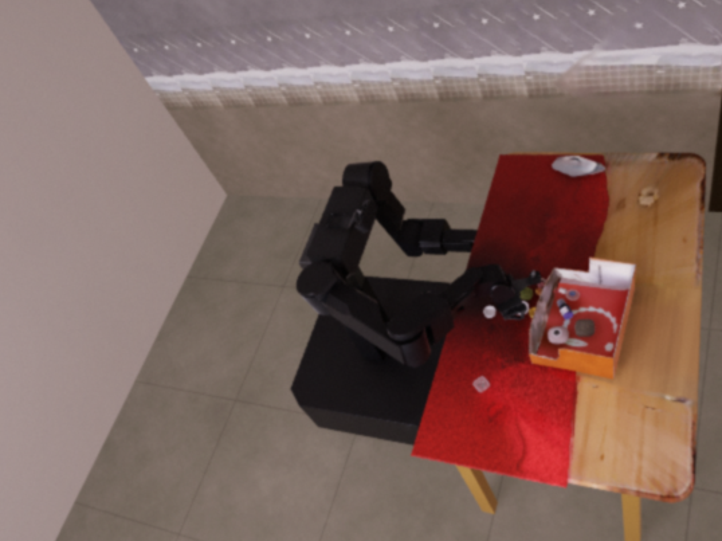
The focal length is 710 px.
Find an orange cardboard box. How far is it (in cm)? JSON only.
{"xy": [609, 270], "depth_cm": 190.7}
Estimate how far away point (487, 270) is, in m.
1.863
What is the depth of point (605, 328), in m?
1.902
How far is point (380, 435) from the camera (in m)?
2.699
